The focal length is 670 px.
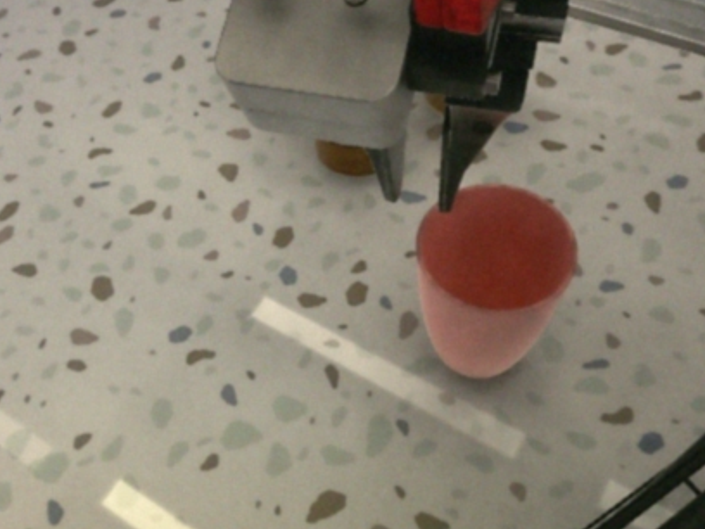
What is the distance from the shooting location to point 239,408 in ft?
1.333

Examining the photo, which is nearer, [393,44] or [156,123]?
[393,44]

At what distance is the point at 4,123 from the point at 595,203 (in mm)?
474

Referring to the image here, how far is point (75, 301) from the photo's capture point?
0.457m

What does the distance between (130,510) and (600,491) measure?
0.265 meters

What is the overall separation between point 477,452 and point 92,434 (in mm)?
233

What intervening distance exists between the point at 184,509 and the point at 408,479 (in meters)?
0.129

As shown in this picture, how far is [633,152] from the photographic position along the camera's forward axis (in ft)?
1.621

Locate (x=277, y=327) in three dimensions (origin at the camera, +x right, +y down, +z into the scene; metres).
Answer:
(-0.049, 0.041, 0.435)

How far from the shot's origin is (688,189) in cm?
47.3

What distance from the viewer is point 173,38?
60.2 cm

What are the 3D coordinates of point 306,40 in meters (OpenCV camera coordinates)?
(-0.010, -0.048, 0.145)

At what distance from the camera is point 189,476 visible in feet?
1.265

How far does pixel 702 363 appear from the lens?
0.402m

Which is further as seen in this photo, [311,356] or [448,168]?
[311,356]

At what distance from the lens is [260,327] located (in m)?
0.436
